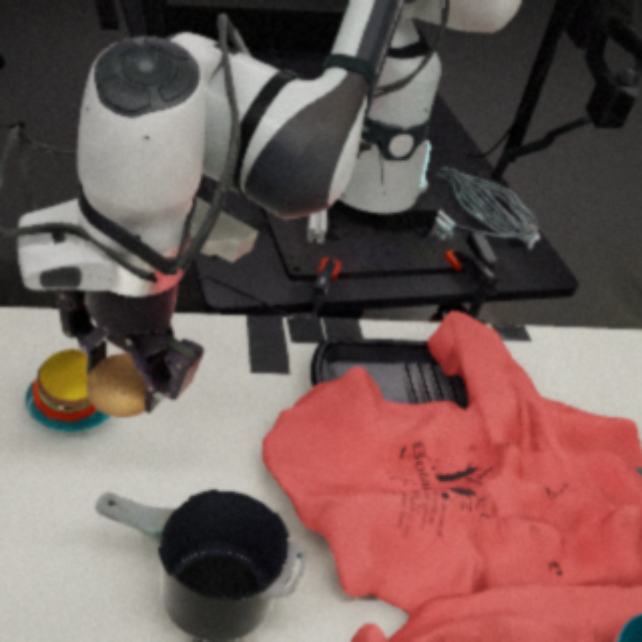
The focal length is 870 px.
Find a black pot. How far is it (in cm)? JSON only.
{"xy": [211, 566], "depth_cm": 84.5}
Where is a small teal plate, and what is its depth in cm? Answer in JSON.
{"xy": [35, 414], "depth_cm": 94.6}
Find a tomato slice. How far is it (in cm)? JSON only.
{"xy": [65, 416], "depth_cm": 94.2}
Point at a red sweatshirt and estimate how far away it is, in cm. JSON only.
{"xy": [524, 552], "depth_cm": 88.9}
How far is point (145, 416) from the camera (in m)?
0.981
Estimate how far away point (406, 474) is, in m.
0.951
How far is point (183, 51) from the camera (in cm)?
57.8
